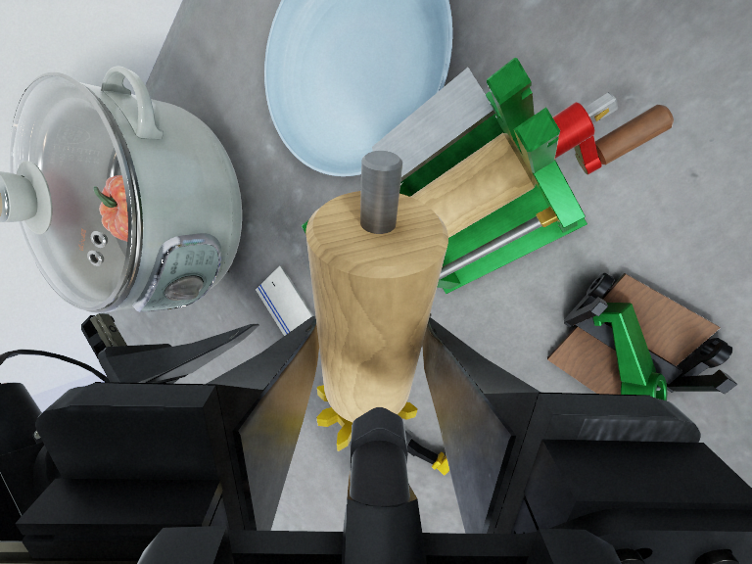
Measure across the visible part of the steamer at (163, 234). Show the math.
Actual size: about 22.8 cm
Opposite edges: (160, 100), (165, 310)
Size in pixels = sqrt((165 - 160)^2 + (310 - 100)^2) = 210 px
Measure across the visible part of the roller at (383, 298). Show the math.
Actual size: about 3.6 cm
Opposite edges: (314, 303), (434, 296)
Size in pixels = sqrt((434 - 314)^2 + (303 - 296)^2) = 120 px
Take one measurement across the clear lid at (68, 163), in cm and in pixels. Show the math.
Actual size: about 22.8 cm
Opposite edges: (68, 75), (68, 303)
Size in pixels = 303 - 75 = 228 px
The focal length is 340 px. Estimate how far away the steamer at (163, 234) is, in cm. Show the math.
Distance from the camera = focal length * actual size / size in pixels = 340 * 22.8 / 210 = 36.9 cm
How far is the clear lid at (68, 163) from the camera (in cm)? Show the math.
Distance from the camera = focal length * actual size / size in pixels = 340 * 22.8 / 228 = 34.0 cm
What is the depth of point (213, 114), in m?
0.425
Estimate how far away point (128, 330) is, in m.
0.601
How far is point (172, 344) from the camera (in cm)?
54.9
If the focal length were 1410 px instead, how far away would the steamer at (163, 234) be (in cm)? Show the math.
Distance from the camera = focal length * actual size / size in pixels = 1410 * 22.8 / 210 = 153.1 cm
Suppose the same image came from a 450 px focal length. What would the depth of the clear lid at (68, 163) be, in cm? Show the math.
Distance from the camera = focal length * actual size / size in pixels = 450 * 22.8 / 228 = 45.0 cm
